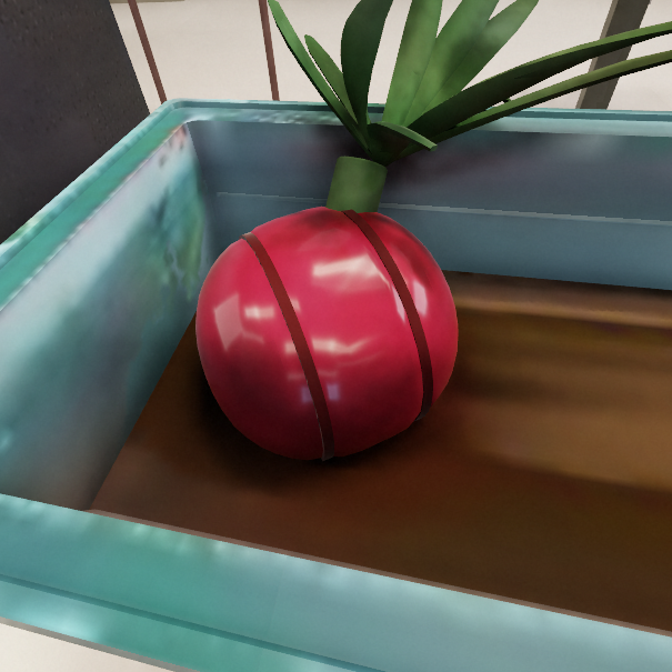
* **the red round vegetable toy near column 369, row 329 camera range:** 0.066m
* **sensor-to-pixel column 72, row 157 distance:** 0.099m
* **pixel column 333, row 562/pixel column 592, row 254 farther from lens:** Pixel column 592, row 254
* **camera range to pixel column 590, row 478:** 0.078m
* **pixel column 559, row 276 observed depth:** 0.112m
* **distance camera to pixel column 394, row 244:** 0.073m
